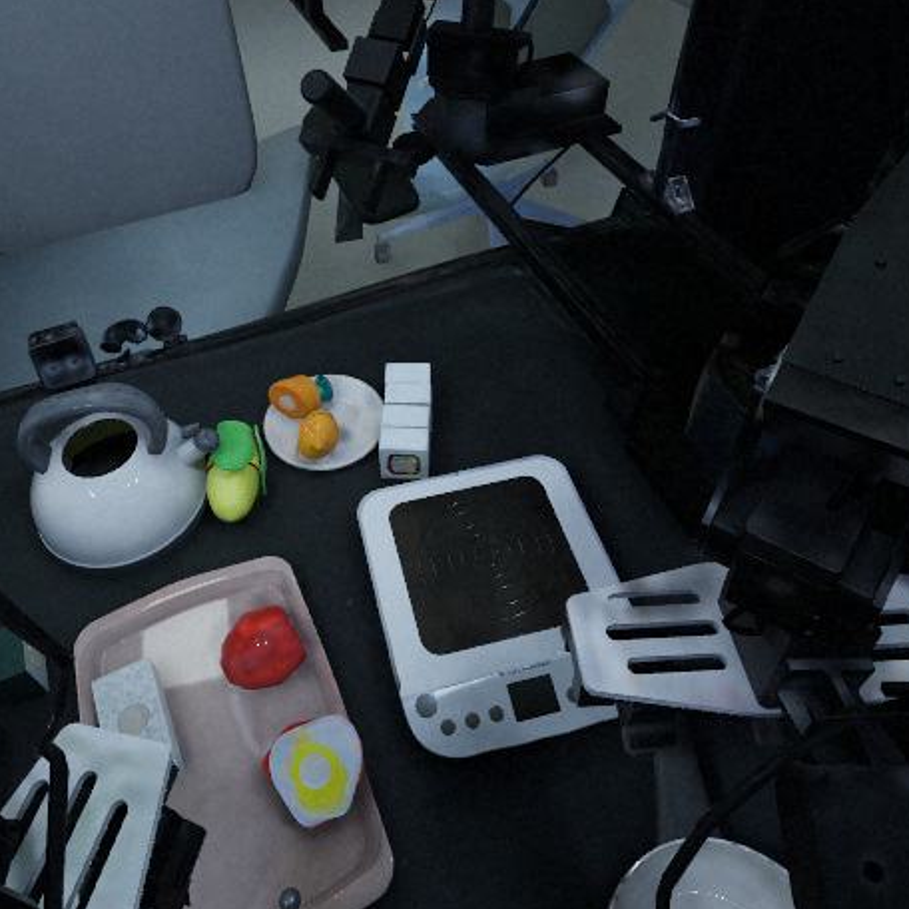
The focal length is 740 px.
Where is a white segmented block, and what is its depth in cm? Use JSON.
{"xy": [409, 447], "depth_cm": 55.2}
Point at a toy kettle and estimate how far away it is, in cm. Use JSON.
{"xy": [108, 487], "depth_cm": 50.4}
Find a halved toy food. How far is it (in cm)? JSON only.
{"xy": [302, 764], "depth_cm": 41.3}
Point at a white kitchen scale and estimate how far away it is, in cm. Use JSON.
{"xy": [473, 612], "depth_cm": 46.6}
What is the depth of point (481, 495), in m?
0.525
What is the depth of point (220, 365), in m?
0.673
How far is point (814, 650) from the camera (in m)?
0.246
